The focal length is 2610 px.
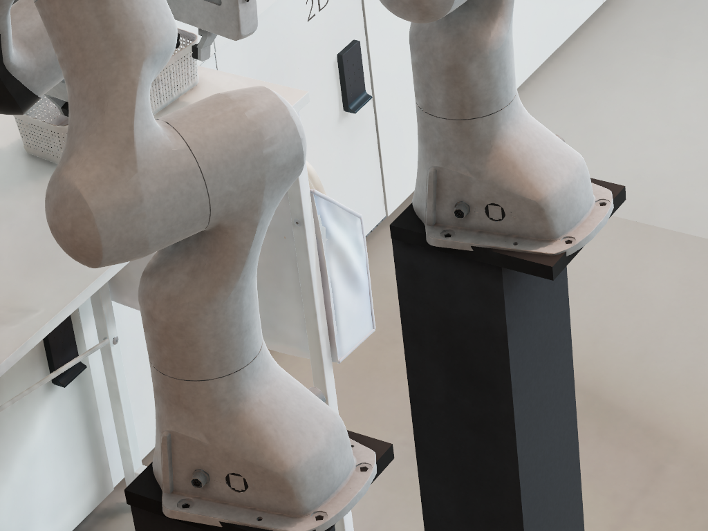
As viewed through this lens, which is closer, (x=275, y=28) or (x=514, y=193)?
(x=514, y=193)

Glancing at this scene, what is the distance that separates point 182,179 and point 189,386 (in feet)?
0.748

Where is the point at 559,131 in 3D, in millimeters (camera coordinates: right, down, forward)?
(351, -228, 4463)

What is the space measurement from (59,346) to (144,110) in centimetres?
125.2

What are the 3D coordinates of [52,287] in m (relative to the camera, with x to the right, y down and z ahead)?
(-0.330, 0.024, 2.864)

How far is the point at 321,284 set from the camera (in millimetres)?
3310

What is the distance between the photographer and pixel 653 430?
3.766 metres

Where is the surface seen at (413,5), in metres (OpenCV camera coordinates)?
(0.060, -0.261, 2.626)

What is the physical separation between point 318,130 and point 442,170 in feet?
3.987

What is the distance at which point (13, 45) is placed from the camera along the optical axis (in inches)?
108.29

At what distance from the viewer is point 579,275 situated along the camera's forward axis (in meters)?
4.105

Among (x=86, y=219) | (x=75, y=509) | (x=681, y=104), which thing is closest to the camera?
(x=86, y=219)

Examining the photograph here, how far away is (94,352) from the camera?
11.641ft

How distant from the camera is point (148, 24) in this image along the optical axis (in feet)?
7.631

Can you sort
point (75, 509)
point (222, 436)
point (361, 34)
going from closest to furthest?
point (222, 436)
point (75, 509)
point (361, 34)

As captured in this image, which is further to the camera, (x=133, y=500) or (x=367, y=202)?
(x=367, y=202)

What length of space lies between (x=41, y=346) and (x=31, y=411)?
9.0 cm

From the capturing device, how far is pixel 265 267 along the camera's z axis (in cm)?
335.0

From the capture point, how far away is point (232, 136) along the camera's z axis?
7.696ft

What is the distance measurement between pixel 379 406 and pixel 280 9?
0.604 metres

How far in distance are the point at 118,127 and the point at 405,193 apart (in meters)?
2.003

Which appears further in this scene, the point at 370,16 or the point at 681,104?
the point at 681,104

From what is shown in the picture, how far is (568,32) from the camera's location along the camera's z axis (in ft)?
15.331
